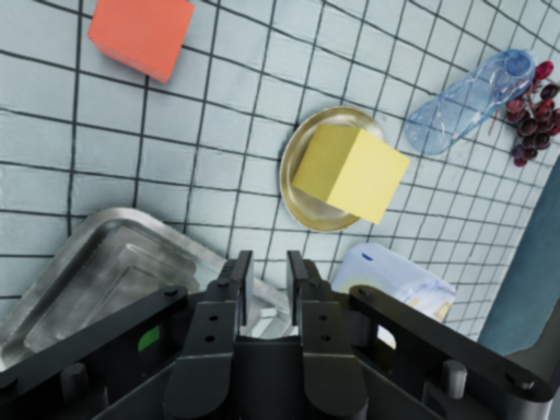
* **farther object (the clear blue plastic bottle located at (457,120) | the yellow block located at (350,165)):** clear blue plastic bottle
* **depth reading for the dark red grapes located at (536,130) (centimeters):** 40.9
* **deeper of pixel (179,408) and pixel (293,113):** pixel (293,113)
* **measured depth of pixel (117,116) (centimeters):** 23.2
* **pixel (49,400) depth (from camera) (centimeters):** 6.7
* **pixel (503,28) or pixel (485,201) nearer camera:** pixel (503,28)
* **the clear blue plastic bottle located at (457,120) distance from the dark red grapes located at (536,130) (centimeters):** 20.6
